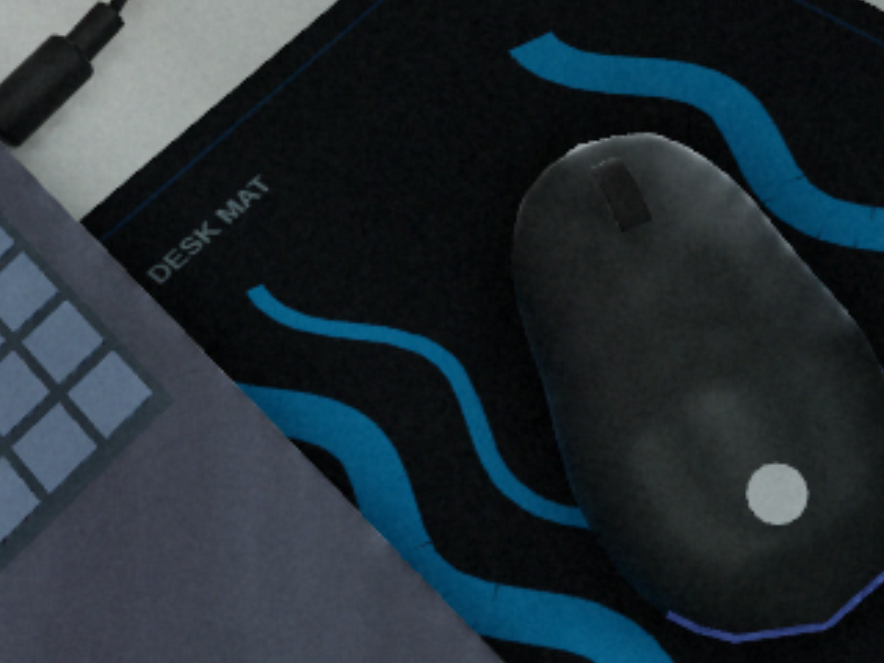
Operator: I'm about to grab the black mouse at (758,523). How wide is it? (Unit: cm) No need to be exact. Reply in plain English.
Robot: About 6 cm, judging by the image.
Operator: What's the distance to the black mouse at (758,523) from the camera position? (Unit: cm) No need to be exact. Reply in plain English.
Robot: It's 24 cm away.
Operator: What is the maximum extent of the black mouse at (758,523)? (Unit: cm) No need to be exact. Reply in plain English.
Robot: It's 10 cm long.
